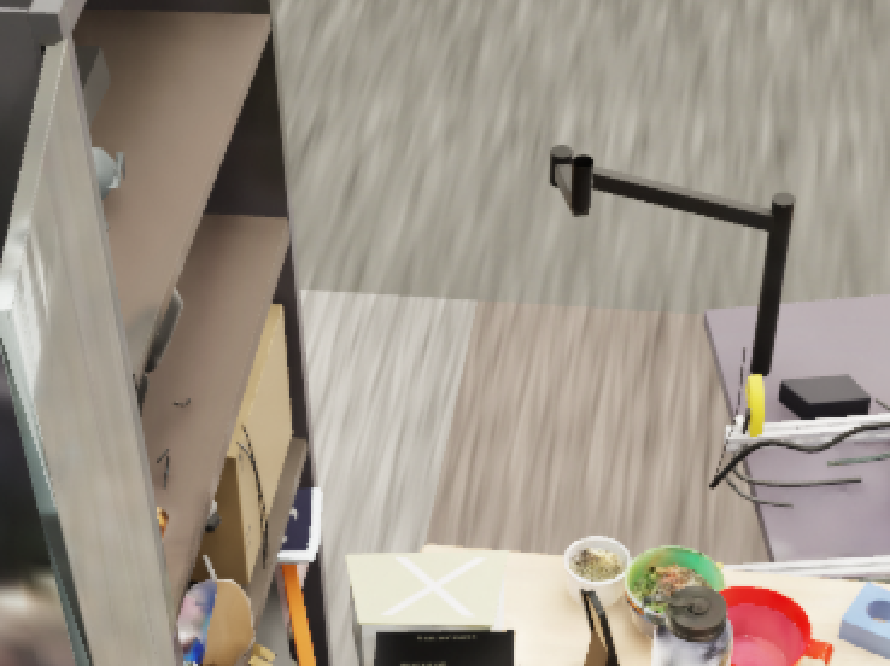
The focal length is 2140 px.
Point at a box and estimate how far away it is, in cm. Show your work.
Position in the image: (445, 606)
Opposite edges: (352, 631), (503, 627)
Apparent size = √((503 − 352)² + (631 − 627)²) = 151 px
True size ≈ 19.0 cm
Depth = focal length × true size / apparent size = 2140 × 19.0 / 151 = 269.3 cm
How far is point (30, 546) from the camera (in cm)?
258.7
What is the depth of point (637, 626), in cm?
272.5
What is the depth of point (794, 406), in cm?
304.0
